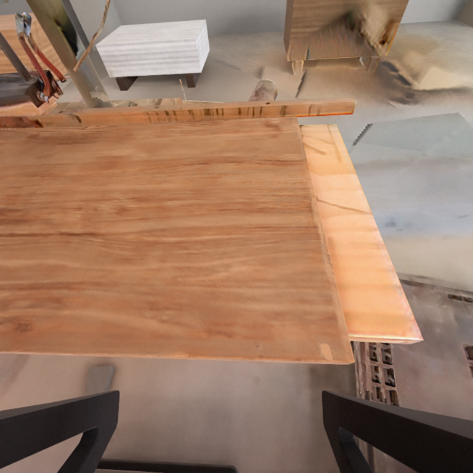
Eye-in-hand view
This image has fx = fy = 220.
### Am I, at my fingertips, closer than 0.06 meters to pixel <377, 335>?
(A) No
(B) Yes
A

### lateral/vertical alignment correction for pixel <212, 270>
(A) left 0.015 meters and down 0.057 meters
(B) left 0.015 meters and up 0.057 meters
B

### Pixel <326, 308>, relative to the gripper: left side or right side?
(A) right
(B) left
A

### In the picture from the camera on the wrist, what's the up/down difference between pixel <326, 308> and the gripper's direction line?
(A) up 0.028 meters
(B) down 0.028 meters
A

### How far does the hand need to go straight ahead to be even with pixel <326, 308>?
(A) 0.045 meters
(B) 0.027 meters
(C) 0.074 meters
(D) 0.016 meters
C

